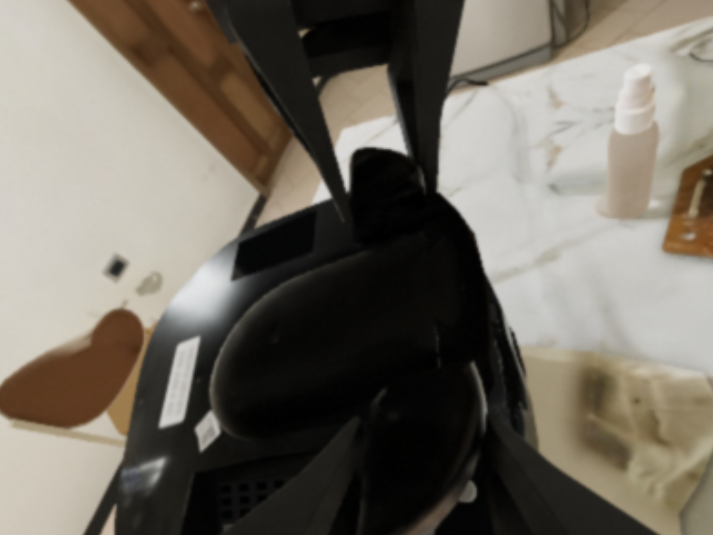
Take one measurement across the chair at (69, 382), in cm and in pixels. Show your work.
True size: about 40.7 cm
Edge pixels: (55, 434), (90, 307)
Size in pixels = sqrt((90 - 55)^2 + (434 - 307)^2) = 132 px
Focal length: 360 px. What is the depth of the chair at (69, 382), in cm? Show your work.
Distance from the camera = focal length * true size / size in pixels = 360 * 40.7 / 132 = 111.0 cm
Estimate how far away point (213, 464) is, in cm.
13.6
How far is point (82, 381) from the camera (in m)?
1.133
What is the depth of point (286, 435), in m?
0.130
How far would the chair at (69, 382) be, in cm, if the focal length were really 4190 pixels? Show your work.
Distance from the camera = focal length * true size / size in pixels = 4190 * 40.7 / 132 = 1291.9 cm
